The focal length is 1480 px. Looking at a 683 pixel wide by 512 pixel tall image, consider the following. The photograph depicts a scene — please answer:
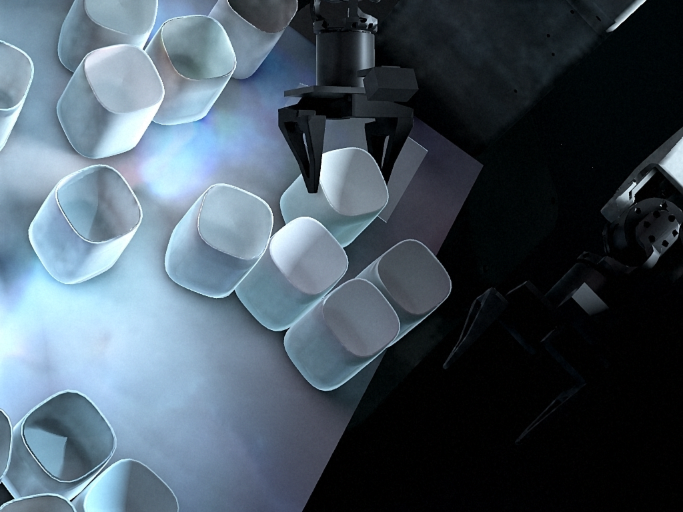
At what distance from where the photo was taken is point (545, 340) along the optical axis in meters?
1.29

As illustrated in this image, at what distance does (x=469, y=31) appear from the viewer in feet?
5.17

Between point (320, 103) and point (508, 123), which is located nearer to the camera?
point (320, 103)

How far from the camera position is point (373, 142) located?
1.49 m

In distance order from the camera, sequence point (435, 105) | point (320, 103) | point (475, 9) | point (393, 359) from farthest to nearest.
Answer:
point (393, 359)
point (435, 105)
point (475, 9)
point (320, 103)

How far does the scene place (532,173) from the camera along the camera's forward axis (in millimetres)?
2136

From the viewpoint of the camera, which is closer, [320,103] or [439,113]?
[320,103]

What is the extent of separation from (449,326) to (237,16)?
0.81 metres

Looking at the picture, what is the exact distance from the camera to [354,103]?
142.0 cm

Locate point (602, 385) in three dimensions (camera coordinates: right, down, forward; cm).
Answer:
(22.7, 11.2, 128.6)

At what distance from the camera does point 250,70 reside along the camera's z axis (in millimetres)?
1536

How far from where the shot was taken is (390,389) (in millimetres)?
2070

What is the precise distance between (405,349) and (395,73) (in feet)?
2.64

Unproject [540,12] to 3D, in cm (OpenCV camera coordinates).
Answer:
(20.1, -24.7, 149.9)

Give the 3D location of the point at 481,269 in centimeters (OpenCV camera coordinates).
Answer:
(19.6, 1.9, 206.8)

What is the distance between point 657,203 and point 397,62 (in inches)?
17.42

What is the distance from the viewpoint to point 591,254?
1320 mm

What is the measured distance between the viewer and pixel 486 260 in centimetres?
207.3

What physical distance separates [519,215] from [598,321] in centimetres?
90.9

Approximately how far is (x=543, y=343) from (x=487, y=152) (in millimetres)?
797

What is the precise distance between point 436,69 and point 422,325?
1.925 feet

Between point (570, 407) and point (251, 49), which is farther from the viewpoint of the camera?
point (251, 49)

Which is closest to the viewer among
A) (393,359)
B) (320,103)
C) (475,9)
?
(320,103)
